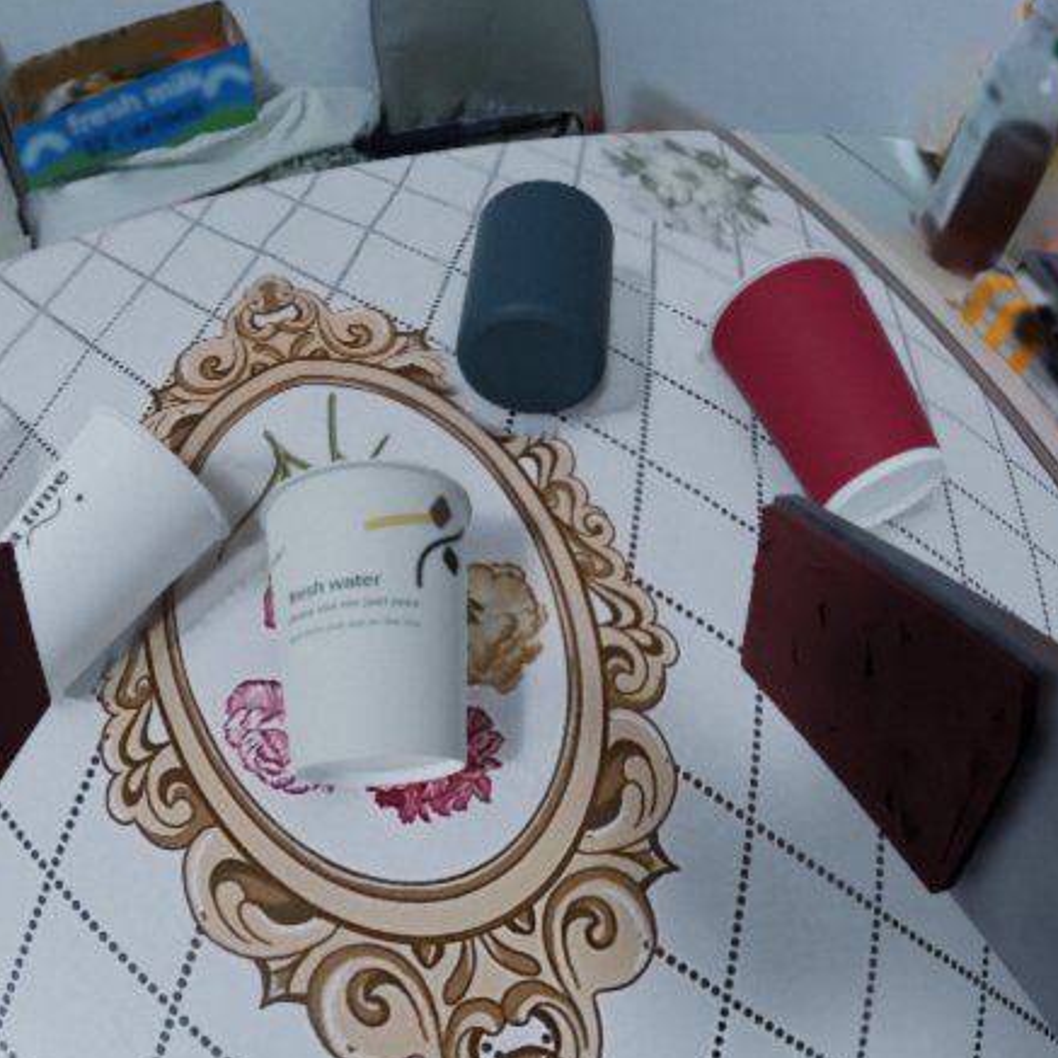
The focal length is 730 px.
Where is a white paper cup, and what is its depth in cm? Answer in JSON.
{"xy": [407, 524], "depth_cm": 21.7}
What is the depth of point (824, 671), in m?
0.07
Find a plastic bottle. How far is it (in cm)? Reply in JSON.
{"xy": [1001, 134], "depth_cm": 33.5}
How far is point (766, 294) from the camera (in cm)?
28.1
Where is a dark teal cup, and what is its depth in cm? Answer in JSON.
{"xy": [538, 286], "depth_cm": 27.8}
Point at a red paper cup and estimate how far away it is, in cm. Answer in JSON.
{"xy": [807, 366], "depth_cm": 26.9}
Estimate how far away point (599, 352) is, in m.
0.29
